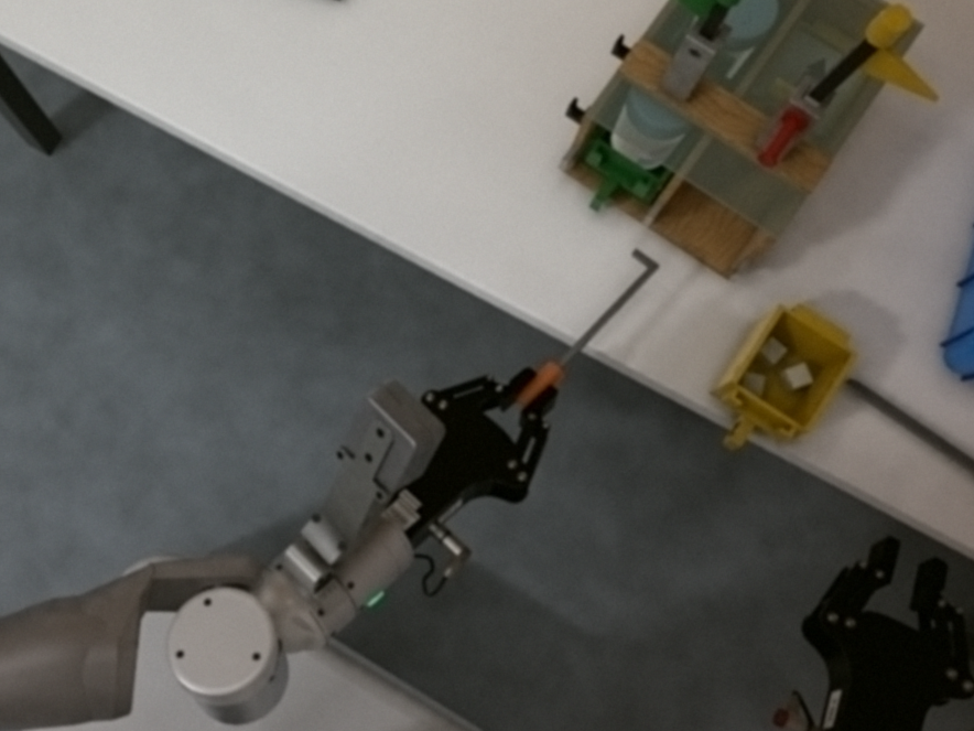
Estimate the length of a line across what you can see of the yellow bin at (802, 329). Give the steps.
Actual size ≈ 10.4 cm
Edge pixels: (736, 448), (821, 316)
Apparent size = √((821 - 736)² + (448 - 316)²) = 157 px
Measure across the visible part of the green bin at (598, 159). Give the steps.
Actual size ≈ 5.9 cm
Edge pixels: (580, 156), (649, 201)
Apparent size = √((649 - 580)² + (201 - 156)²) = 82 px
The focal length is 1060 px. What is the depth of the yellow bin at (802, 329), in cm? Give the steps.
Depth = focal length · actual size / apparent size = 1060 · 10.4 / 157 = 70.2 cm
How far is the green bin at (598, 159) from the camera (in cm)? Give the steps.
Depth = focal length · actual size / apparent size = 1060 · 5.9 / 82 = 76.3 cm
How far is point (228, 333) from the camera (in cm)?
139.4
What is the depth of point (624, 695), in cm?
129.2
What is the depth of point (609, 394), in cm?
136.5
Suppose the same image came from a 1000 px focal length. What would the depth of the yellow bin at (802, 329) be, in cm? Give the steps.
Depth = focal length · actual size / apparent size = 1000 · 10.4 / 157 = 66.2 cm
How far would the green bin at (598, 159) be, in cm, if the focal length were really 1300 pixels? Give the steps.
Depth = focal length · actual size / apparent size = 1300 · 5.9 / 82 = 93.5 cm
